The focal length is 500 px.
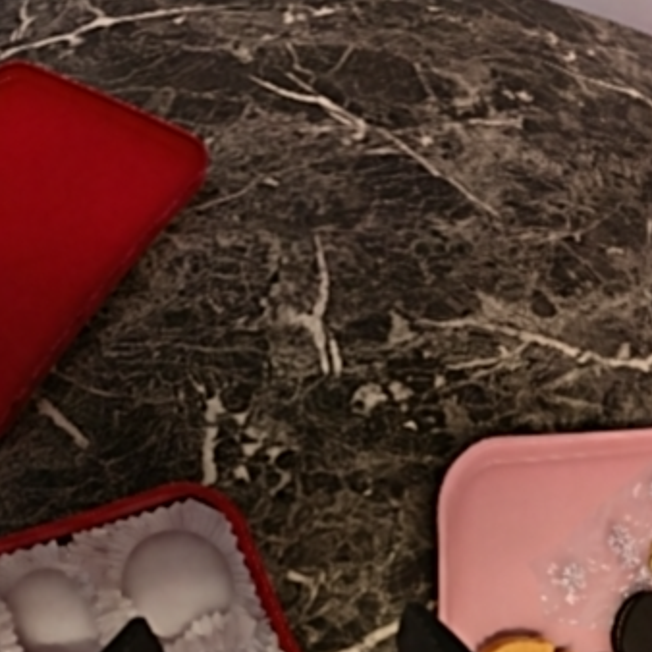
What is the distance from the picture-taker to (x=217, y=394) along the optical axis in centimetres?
20.4

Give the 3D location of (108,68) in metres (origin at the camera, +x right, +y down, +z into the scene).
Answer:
(-0.136, -0.168, 0.268)

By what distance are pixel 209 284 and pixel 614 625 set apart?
26.0 centimetres

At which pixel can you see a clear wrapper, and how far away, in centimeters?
(581, 587), 19.0 centimeters

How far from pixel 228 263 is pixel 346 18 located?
22.6 centimetres

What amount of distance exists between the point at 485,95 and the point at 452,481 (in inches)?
10.13

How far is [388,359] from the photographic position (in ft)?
0.729

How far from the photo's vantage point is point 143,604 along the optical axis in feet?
0.539

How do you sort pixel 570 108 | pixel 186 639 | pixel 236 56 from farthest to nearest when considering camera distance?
pixel 570 108
pixel 236 56
pixel 186 639

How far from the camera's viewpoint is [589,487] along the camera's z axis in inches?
8.32

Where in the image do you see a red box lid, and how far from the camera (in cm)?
(2,259), 21.0 cm

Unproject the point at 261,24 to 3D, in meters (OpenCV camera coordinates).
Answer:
(-0.042, -0.212, 0.301)

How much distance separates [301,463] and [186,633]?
3.34 inches

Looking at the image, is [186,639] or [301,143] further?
[301,143]

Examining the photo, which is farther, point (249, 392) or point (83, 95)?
point (83, 95)

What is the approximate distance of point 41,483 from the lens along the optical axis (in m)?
0.177

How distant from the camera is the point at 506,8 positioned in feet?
1.208

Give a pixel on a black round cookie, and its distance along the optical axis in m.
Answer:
(641, 643), 0.174 m

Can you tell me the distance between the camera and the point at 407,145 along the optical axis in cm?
27.4

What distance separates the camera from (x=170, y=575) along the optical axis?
17.1cm
